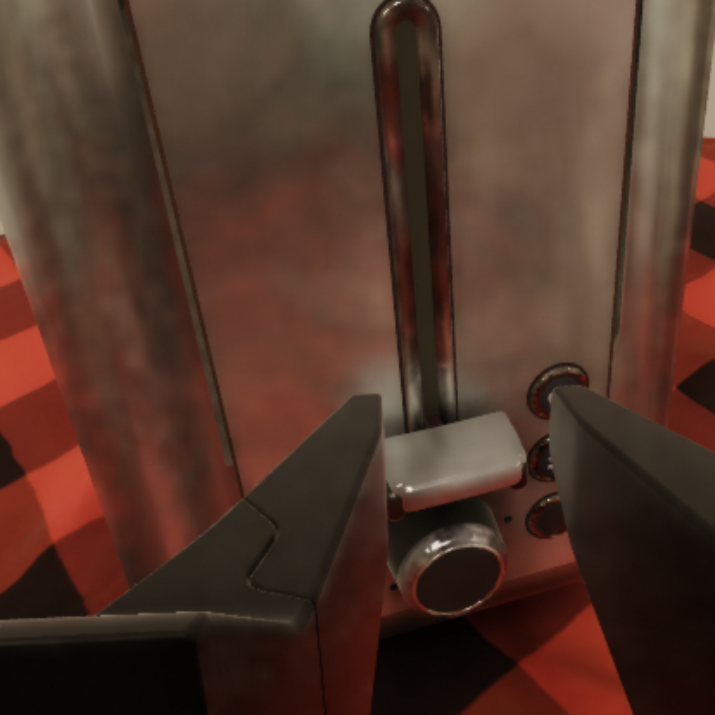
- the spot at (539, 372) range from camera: 0.164 metres
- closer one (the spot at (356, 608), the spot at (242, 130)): the spot at (356, 608)
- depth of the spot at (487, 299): 0.151 metres
